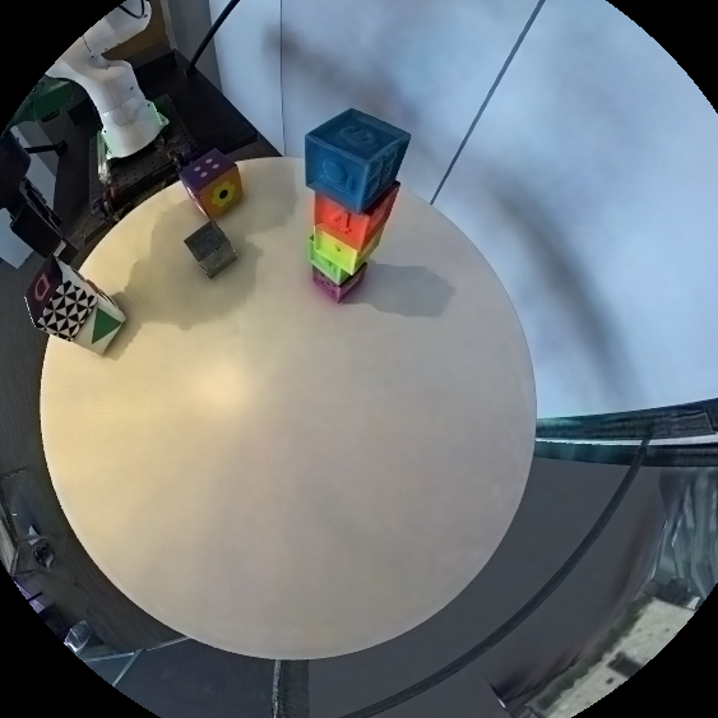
Seen from the camera, the grey cube at pixel (211, 236) lies at a depth of 14.1 in.
Seen from the camera, the patterned plush cube at pixel (50, 301) lies at a depth of 8.0 in.
Seen from the camera, the multicoloured cube at pixel (216, 186) lies at a depth of 14.2 in.
Seen from the camera, pixel (398, 153) lies at a depth of 7.1 in.
Seen from the camera, the red cube at pixel (348, 234) lies at a depth of 9.6 in.
Seen from the camera, pixel (417, 473) lies at a depth of 15.1 in.
